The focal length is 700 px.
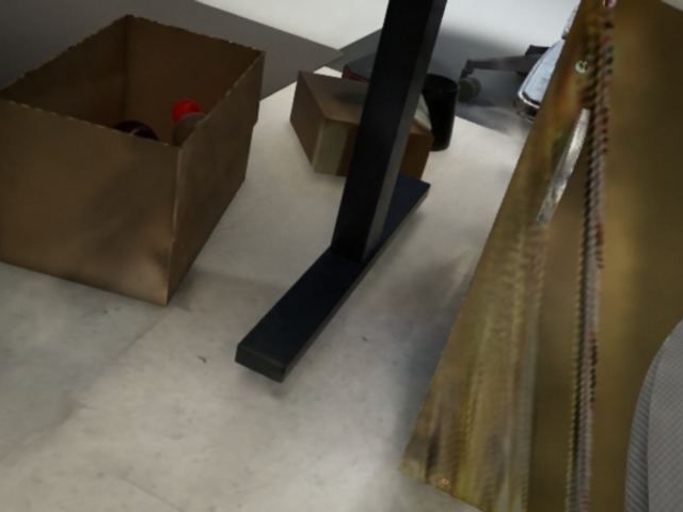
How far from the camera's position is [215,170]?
971 mm

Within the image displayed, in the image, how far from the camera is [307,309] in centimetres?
90.1

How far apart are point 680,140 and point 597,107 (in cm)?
6.4

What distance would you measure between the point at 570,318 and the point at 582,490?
0.658 feet

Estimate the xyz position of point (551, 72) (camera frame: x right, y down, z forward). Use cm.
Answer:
(19.9, -17.5, 66.7)

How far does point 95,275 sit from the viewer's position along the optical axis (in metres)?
0.92

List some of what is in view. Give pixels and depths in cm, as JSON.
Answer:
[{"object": "cardboard box", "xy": [134, 241], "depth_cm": 87.5}]

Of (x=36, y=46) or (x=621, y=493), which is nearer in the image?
(x=621, y=493)

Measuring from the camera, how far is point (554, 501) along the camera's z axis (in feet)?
2.37

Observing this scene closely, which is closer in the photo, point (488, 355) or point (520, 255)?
point (520, 255)

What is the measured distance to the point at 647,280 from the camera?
0.58 m

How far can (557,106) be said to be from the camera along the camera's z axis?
54.1 cm

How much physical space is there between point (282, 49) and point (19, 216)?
1097mm

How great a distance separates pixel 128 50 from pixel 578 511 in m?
0.94

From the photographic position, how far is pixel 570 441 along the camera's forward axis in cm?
68.0

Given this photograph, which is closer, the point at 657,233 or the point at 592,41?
the point at 592,41

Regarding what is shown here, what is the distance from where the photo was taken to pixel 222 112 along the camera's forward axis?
0.94m

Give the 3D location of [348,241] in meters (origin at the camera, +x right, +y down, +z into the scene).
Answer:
(0.010, -0.021, 1.002)
